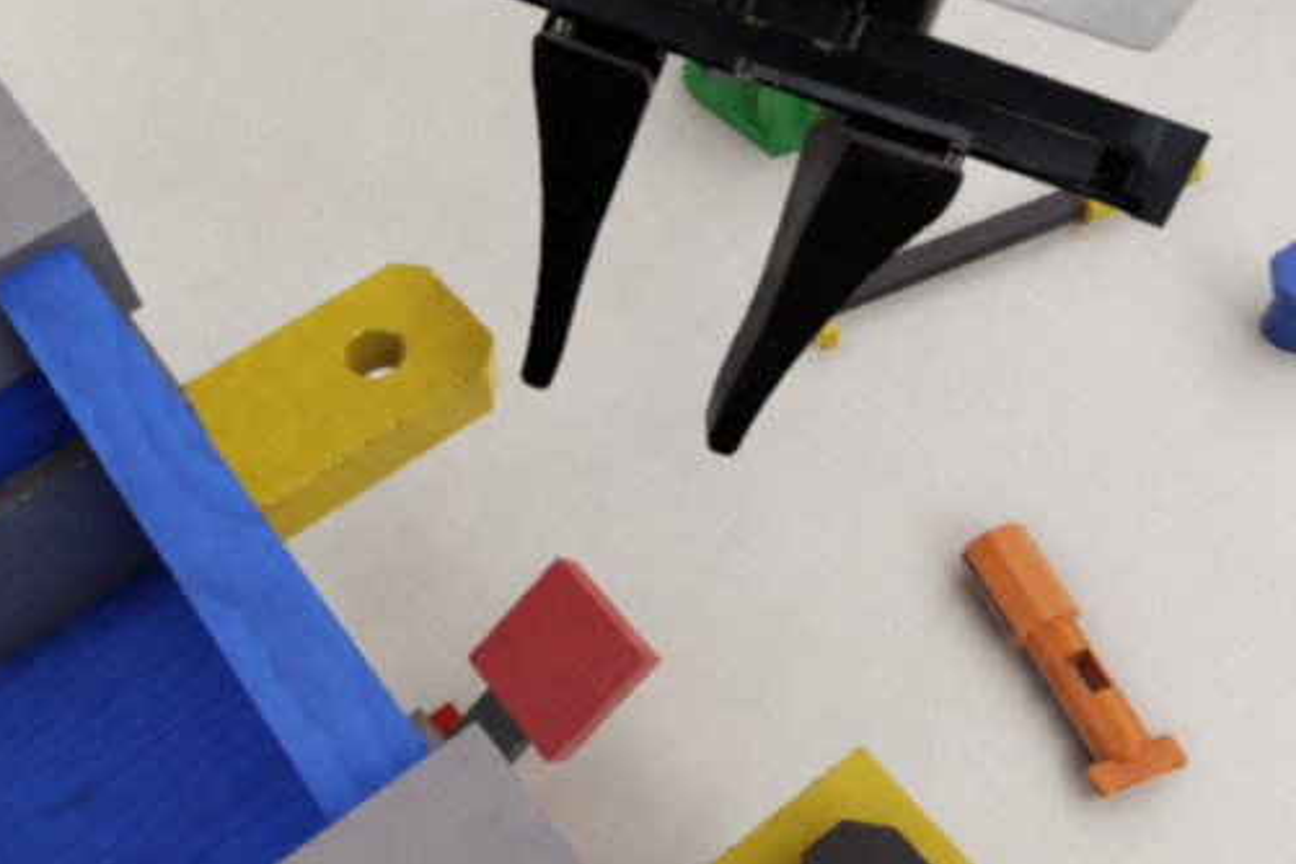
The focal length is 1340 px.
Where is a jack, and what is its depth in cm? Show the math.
Location: (565, 648)
Edges: (483, 637), (589, 736)
Size in pixels = √((589 - 483)² + (736 - 637)²) = 145 px
Actual size ≈ 3.3 cm
Distance from the camera = focal length × actual size / size in pixels = 1340 × 3.3 / 145 = 30.5 cm
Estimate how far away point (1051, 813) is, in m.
0.359
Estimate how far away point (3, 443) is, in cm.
24.1
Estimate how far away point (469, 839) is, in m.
0.147
